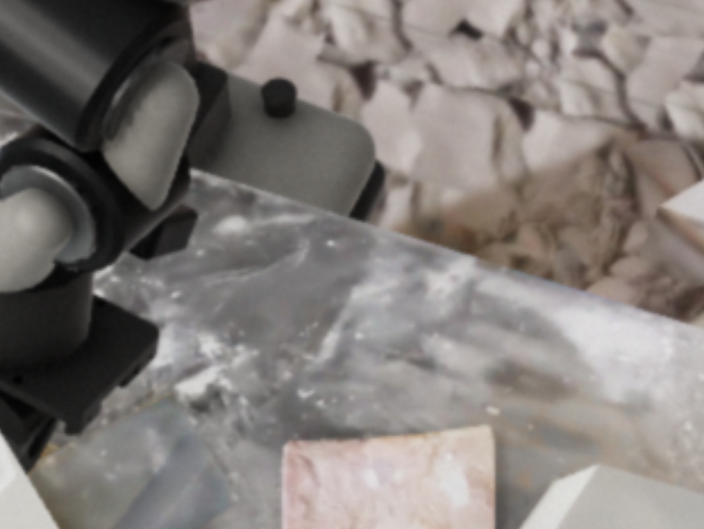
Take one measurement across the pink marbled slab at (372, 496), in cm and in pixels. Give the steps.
True size ≈ 10.9 cm
Opposite edges: (281, 504), (494, 487)
Size in the image = √((494 - 281)² + (504 - 487)²) = 214 px
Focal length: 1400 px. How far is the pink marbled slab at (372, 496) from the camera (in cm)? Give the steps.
Depth = focal length × true size / size in the image = 1400 × 10.9 / 214 = 71.3 cm
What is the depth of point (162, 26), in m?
0.48
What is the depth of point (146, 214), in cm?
53.0
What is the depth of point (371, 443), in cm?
73.6
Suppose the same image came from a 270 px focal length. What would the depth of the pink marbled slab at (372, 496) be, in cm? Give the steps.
Depth = focal length × true size / size in the image = 270 × 10.9 / 214 = 13.8 cm
